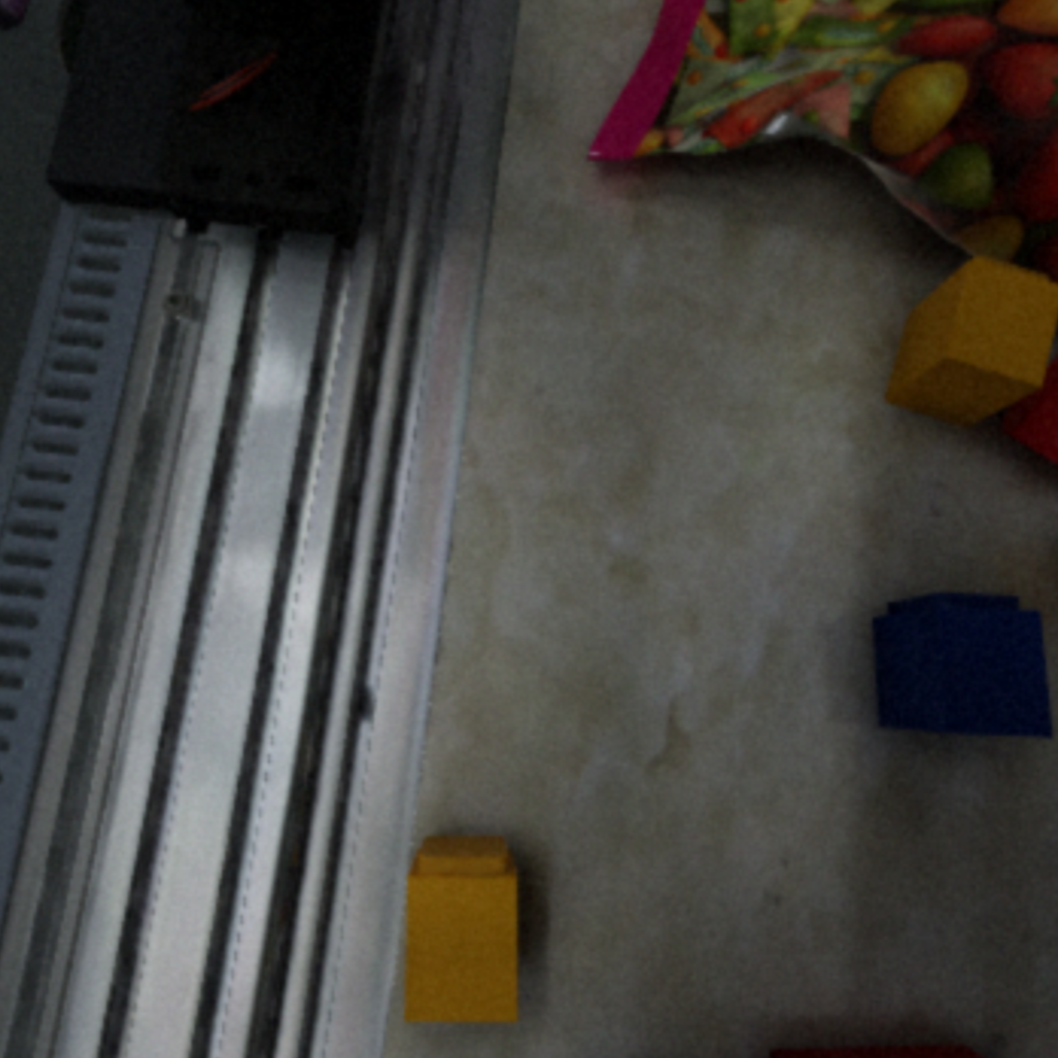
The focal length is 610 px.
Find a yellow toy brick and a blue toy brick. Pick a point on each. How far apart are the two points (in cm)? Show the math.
Yellow toy brick: pixel (983, 311), depth: about 20.2 cm
Blue toy brick: pixel (956, 685), depth: about 18.4 cm
Gap across the image: about 12.3 cm
Depth gap = 20.2 - 18.4 = 1.8 cm
Straight-line distance = sqrt(gap across the image^2 + depth gap^2) = sqrt(12.3^2 + 1.8^2) = 12.4 cm
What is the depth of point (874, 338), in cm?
23.5
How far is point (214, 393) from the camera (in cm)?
23.4
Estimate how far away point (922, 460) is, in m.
0.228
